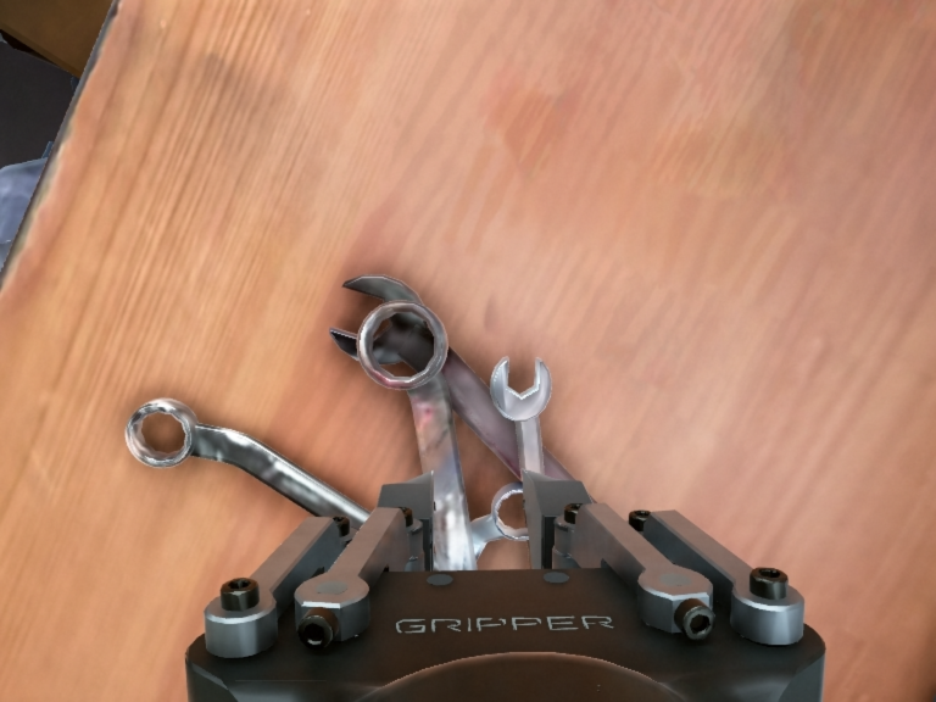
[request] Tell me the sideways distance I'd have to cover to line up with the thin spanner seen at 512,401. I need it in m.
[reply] right by 0.013 meters
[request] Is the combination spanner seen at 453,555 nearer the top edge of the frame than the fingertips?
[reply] no
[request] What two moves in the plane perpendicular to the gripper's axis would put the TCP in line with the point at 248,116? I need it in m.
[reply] left by 0.073 meters, up by 0.107 meters
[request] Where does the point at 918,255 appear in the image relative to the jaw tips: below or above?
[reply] above
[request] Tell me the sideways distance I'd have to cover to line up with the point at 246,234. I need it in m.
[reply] left by 0.075 meters
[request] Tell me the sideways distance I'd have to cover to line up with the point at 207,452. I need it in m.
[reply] left by 0.089 meters
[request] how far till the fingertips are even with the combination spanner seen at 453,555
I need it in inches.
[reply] ~1.2 inches
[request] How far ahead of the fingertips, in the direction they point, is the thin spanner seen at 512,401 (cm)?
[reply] ~2.6 centimeters
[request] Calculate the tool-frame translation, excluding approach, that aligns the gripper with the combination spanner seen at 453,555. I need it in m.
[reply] left by 0.006 meters, down by 0.036 meters
